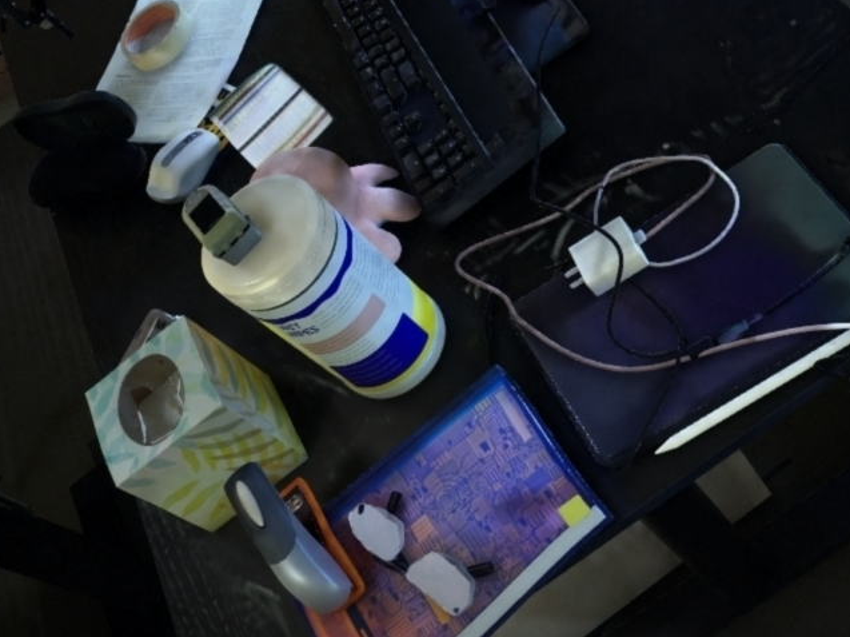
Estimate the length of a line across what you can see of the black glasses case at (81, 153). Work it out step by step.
Actual size: about 11.7 cm
Endpoints: (68, 97), (92, 200)
Size in pixels = sqrt((92 - 68)^2 + (200 - 97)^2) = 106 px
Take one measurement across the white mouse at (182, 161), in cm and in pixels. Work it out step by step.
Actual size: about 9.8 cm
Endpoints: (160, 202), (201, 128)
Size in pixels = sqrt((201 - 160)^2 + (202 - 128)^2) = 85 px
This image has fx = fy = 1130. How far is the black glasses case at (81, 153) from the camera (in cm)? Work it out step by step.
Distance = focal length * actual size / size in pixels = 1130 * 11.7 / 106 = 124.7 cm
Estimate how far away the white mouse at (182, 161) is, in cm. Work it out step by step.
Distance = focal length * actual size / size in pixels = 1130 * 9.8 / 85 = 130.3 cm
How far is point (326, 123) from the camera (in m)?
1.21
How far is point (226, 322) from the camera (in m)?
1.14
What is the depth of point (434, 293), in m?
1.04
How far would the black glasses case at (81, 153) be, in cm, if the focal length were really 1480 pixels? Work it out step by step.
Distance = focal length * actual size / size in pixels = 1480 * 11.7 / 106 = 163.4 cm
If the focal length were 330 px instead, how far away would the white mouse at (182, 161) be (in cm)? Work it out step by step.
Distance = focal length * actual size / size in pixels = 330 * 9.8 / 85 = 38.0 cm
